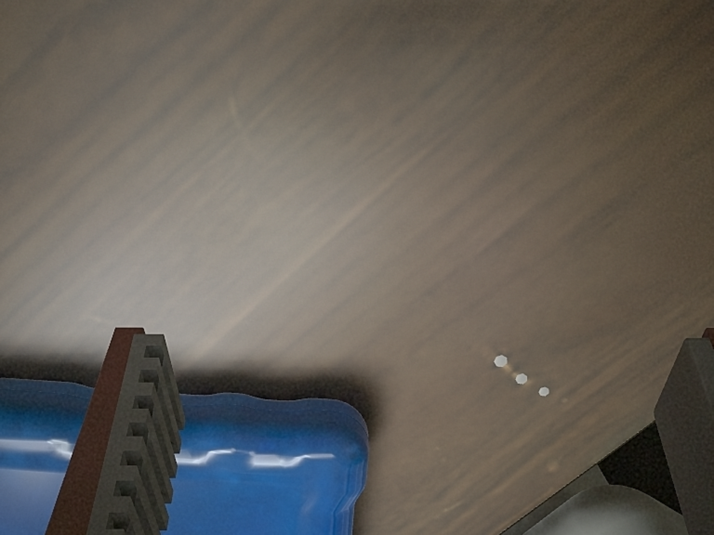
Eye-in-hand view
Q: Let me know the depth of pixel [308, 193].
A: 9.0in
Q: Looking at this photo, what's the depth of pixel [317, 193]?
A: 9.0in
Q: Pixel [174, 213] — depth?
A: 9.1in
